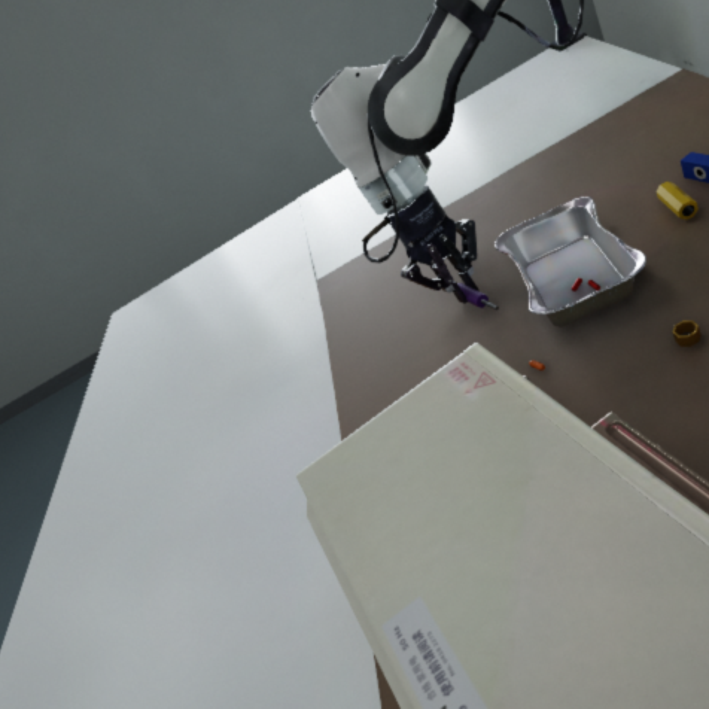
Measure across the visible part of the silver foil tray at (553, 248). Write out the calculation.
Actual size: about 13.3 cm
Edge pixels: (525, 284), (618, 238)
Size in pixels = sqrt((618 - 525)^2 + (284 - 238)^2) = 104 px
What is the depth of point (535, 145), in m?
1.246
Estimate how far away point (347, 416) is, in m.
0.923
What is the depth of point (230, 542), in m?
0.853
